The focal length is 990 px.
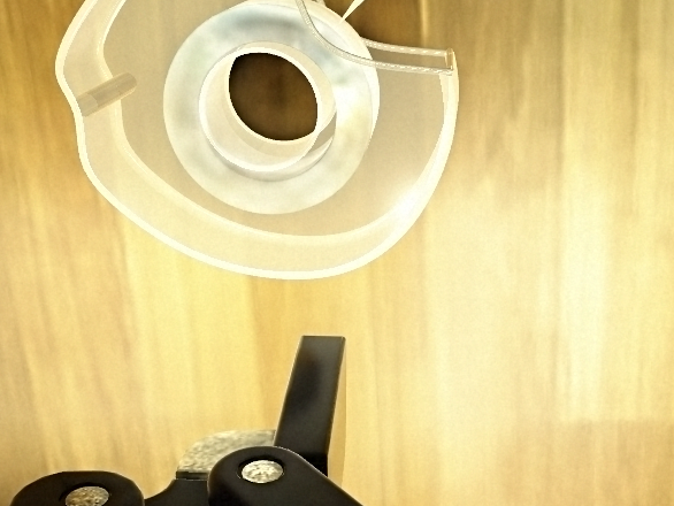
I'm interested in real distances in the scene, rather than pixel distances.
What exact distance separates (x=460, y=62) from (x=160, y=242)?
7.5cm

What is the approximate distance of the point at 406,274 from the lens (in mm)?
214

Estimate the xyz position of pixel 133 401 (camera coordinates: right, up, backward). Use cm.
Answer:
(-4.7, -3.5, -23.1)

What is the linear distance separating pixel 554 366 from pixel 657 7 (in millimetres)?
79

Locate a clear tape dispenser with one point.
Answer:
[222,176]

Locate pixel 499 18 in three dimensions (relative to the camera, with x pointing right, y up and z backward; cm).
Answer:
(3.2, 4.6, -19.5)

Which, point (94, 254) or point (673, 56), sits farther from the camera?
point (94, 254)

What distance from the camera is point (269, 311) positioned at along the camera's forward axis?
0.220 metres

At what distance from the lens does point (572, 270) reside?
0.210 m

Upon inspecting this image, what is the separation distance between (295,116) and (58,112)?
5.0 cm

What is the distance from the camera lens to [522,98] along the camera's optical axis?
19.9cm

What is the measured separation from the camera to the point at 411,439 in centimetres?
22.7

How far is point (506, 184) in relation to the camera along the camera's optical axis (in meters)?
0.205

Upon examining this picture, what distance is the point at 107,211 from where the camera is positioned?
0.711ft

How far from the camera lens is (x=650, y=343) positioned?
0.700 ft

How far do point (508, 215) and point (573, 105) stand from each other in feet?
0.086

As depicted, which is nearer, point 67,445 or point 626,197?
point 626,197

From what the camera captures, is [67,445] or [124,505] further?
[67,445]
